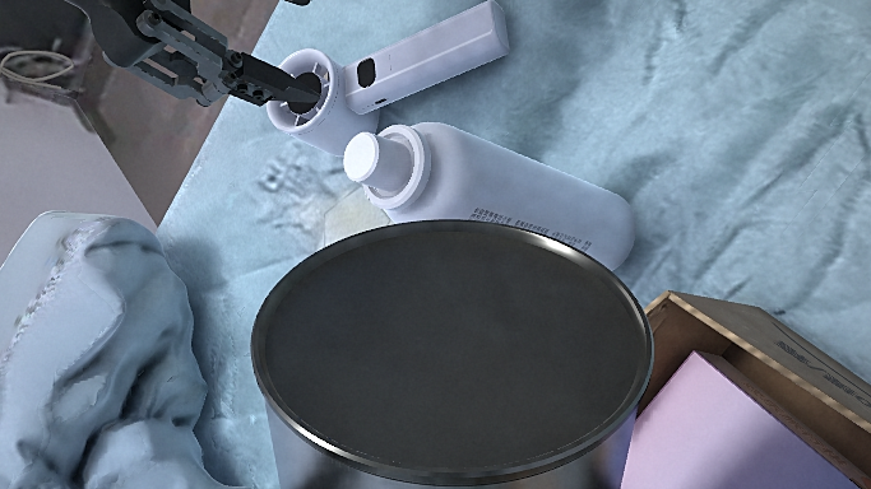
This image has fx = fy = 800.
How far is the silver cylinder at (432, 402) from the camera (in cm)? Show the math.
Real size ≈ 7.1 cm
Edges: (265, 404), (641, 400)
Apparent size = √((641 - 265)² + (404 - 400)²) = 376 px
Distance = focal length · real size / apparent size = 800 · 7.1 / 376 = 15.1 cm
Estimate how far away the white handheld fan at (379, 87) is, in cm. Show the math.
Real size ≈ 15.8 cm
Edges: (269, 117), (507, 53)
Apparent size = √((507 - 269)² + (117 - 53)²) = 246 px
Distance = focal length · real size / apparent size = 800 · 15.8 / 246 = 51.4 cm
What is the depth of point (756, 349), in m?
0.286
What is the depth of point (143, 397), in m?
0.595
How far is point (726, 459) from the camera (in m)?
0.325
